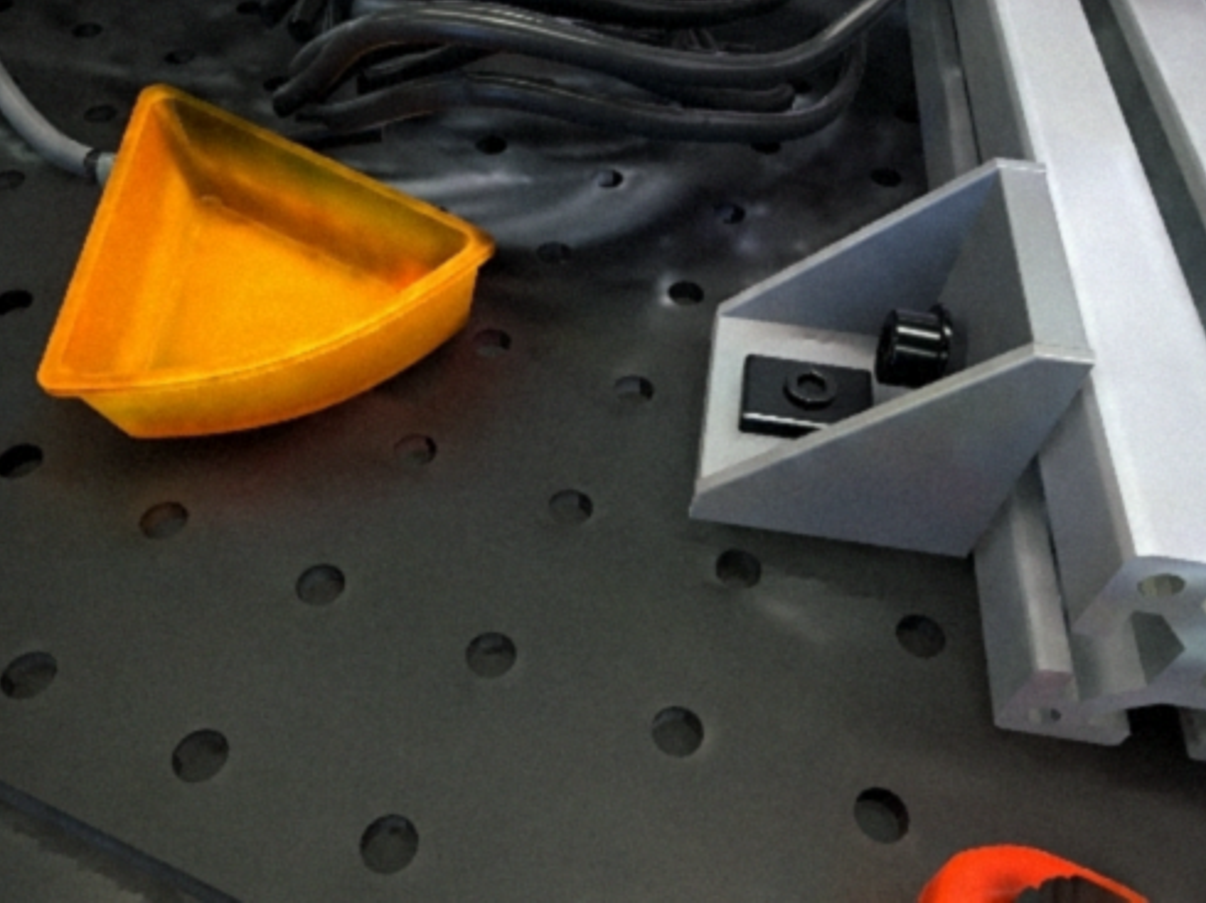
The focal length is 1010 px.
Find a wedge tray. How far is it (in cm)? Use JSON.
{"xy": [220, 303], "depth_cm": 16.7}
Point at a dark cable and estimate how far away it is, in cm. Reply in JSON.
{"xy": [498, 82], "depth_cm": 15.8}
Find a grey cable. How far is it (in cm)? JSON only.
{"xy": [20, 107], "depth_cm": 19.3}
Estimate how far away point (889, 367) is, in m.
0.14
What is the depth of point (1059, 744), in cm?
12.6
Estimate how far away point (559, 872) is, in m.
0.11
